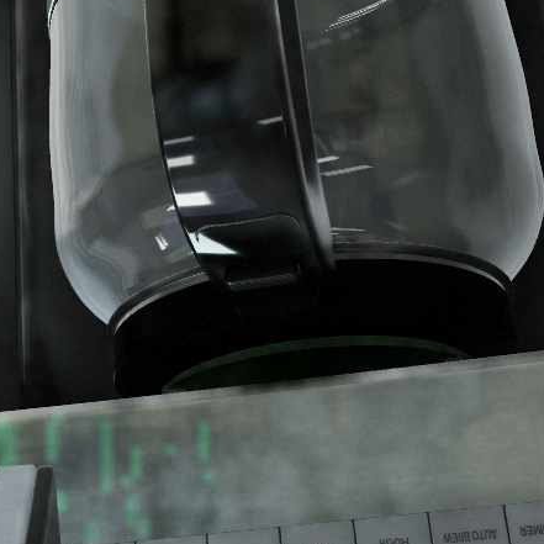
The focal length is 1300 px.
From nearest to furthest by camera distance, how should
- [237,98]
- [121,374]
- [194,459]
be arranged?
[237,98]
[194,459]
[121,374]

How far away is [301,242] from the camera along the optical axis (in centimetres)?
29.7

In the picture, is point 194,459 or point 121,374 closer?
point 194,459

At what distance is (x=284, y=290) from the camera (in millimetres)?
312

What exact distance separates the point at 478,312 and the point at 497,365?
5.0 cm

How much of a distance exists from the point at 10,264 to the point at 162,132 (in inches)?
4.83

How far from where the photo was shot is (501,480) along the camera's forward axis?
29.2cm

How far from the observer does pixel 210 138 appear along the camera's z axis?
277mm

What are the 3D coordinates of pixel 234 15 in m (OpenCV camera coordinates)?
(-0.008, -0.056, 0.280)

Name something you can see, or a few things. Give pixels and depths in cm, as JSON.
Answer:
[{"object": "glass coffee pot", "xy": [329, 61], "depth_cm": 33.8}]

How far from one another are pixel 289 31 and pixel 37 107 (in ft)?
0.430

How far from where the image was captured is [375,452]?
0.296 meters

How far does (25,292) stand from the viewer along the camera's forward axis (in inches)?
15.45

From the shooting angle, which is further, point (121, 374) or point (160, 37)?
point (121, 374)

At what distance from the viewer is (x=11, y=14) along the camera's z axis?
0.416 metres

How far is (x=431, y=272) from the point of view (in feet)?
1.126

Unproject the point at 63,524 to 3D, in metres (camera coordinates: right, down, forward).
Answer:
(-0.048, 0.057, 0.298)

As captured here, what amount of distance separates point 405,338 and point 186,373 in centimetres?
5.9
